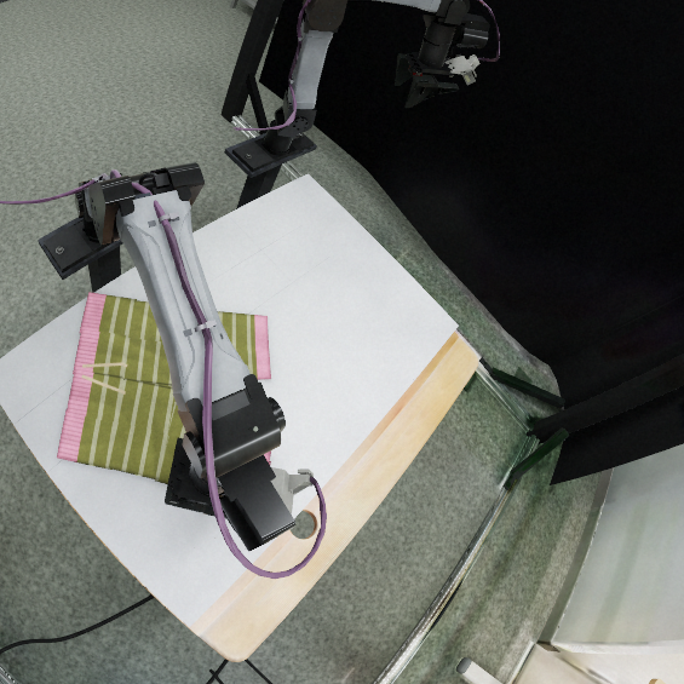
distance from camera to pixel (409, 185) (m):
1.69
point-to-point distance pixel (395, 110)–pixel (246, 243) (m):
1.08
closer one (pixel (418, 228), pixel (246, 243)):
pixel (246, 243)
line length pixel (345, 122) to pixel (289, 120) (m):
1.05
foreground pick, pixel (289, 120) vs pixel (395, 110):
pixel (289, 120)
